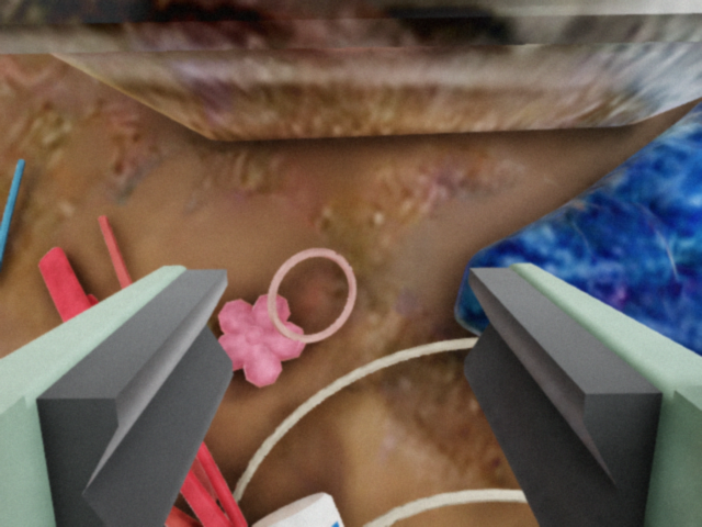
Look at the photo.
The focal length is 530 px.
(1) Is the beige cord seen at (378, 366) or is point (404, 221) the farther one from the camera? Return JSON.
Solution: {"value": "point (404, 221)"}
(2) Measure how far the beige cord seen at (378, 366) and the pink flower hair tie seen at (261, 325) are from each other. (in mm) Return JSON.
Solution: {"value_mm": 37}
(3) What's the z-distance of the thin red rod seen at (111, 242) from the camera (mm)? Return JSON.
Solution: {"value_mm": 173}
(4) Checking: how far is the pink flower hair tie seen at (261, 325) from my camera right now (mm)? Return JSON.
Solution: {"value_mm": 158}
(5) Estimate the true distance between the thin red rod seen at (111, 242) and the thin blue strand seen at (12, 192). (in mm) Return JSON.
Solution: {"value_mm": 36}
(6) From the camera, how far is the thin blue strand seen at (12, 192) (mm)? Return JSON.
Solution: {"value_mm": 174}
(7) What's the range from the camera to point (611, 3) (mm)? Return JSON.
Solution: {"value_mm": 96}
